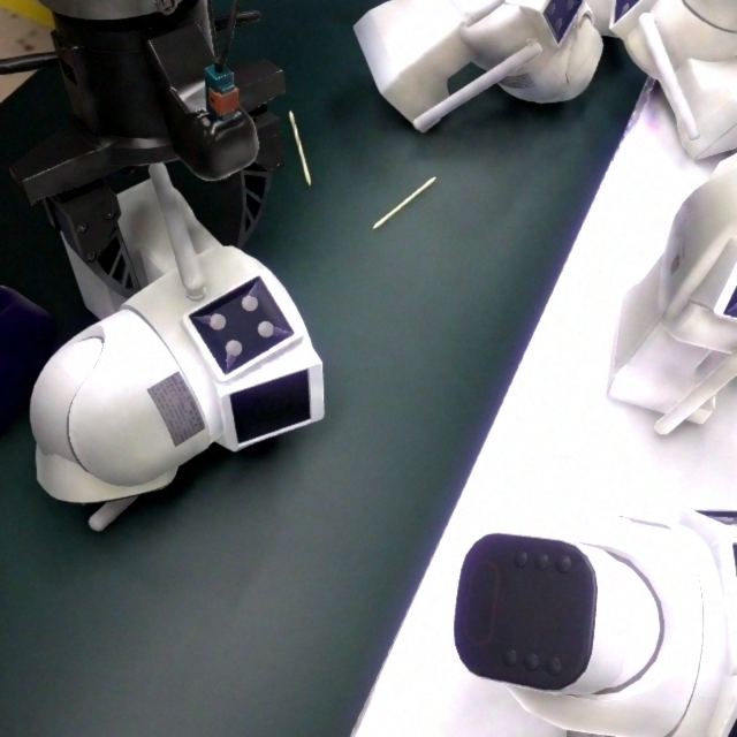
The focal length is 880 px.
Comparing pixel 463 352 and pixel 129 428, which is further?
pixel 463 352

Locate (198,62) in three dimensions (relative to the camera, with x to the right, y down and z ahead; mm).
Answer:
(-74, -134, 386)

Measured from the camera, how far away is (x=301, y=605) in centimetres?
49.5

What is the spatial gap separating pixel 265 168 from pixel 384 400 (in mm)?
168

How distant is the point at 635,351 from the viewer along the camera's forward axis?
1.798 ft

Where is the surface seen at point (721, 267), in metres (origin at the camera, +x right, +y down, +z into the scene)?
(0.185, -0.053, 0.463)

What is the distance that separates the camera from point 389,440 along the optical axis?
56.1 cm

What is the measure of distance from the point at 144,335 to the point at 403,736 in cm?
24.1

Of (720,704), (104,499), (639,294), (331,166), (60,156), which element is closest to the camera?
(720,704)

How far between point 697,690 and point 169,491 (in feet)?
0.998

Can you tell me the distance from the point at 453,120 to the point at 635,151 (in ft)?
0.490

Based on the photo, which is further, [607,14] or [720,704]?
[607,14]

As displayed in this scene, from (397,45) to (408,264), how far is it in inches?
6.55

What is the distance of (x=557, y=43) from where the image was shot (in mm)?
648

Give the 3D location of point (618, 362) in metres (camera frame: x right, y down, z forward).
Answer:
(0.159, -0.004, 0.563)

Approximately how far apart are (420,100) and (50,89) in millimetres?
280

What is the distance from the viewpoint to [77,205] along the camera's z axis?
0.429m

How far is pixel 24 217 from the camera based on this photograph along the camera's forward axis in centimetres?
60.0

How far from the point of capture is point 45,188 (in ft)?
1.376

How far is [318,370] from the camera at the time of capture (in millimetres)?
470

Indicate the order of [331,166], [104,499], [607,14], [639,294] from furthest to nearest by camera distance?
[607,14] > [331,166] > [639,294] > [104,499]

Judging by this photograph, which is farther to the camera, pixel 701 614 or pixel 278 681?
pixel 278 681

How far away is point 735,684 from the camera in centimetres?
33.3
